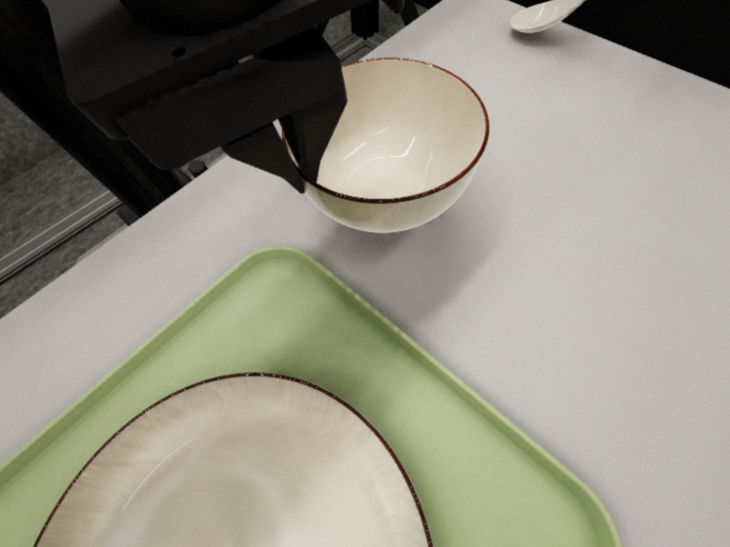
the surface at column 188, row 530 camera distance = 6.5 in.
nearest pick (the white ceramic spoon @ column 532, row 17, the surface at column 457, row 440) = The surface at column 457, row 440.
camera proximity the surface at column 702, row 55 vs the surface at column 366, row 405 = The surface at column 366, row 405.
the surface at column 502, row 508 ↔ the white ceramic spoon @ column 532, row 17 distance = 17.2 in.
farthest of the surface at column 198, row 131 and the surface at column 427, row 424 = The surface at column 427, row 424.
